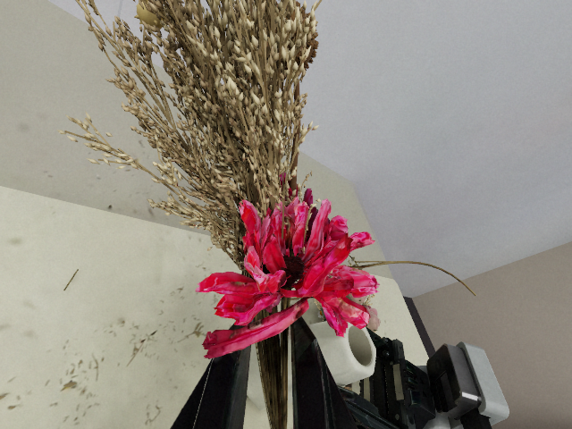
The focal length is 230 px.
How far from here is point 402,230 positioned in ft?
4.196

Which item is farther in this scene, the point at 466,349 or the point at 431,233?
the point at 431,233

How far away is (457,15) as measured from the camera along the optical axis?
1.722 feet

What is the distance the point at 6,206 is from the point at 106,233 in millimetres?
77

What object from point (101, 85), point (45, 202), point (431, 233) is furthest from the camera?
point (431, 233)

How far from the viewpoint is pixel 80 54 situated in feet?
1.203

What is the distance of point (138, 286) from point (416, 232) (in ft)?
4.628

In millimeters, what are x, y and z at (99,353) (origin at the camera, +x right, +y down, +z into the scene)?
(-159, 118, 195)

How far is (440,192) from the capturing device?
1.047 metres

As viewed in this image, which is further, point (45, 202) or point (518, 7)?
point (518, 7)

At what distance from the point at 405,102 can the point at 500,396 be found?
718 millimetres

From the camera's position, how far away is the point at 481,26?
0.547 m

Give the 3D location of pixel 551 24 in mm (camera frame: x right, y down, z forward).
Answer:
(652, -466, 563)

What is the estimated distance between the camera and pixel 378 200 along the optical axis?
1.038 metres

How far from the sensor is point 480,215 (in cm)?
126.0

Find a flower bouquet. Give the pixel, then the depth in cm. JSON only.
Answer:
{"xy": [311, 254], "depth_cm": 8.3}

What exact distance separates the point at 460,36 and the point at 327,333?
29.73 inches

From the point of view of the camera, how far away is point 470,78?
0.644 m
